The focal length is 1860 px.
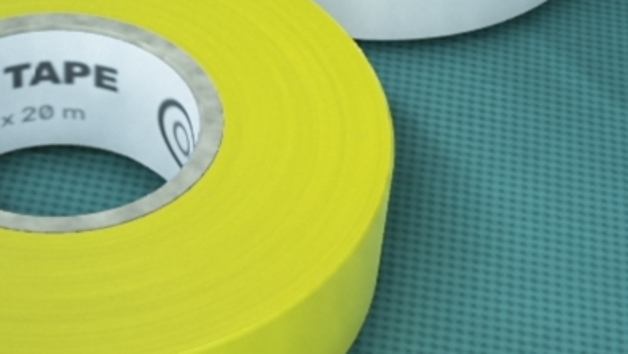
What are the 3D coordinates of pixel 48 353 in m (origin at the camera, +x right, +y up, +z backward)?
(-0.026, -0.017, -0.186)

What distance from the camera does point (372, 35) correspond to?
0.255 metres

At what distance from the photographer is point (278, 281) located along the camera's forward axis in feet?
0.642

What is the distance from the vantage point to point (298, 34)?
226 mm

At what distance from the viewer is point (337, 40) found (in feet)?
0.741

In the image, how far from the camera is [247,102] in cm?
21.6

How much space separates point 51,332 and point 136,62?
0.047 m

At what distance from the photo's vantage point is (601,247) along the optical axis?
0.764ft

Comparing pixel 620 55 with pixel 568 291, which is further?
pixel 620 55

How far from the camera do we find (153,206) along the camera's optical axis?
20.2cm

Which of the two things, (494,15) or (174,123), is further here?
(494,15)

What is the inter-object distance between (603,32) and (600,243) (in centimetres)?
4.4

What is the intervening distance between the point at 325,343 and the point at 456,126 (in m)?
0.052

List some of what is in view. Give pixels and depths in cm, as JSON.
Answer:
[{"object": "yellow tape", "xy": [179, 302], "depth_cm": 19.2}]

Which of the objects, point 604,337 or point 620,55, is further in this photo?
point 620,55

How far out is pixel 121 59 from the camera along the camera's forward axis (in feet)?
0.738

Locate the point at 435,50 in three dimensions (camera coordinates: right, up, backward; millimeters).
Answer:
(17, 18, -259)

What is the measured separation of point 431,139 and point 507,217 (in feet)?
0.055
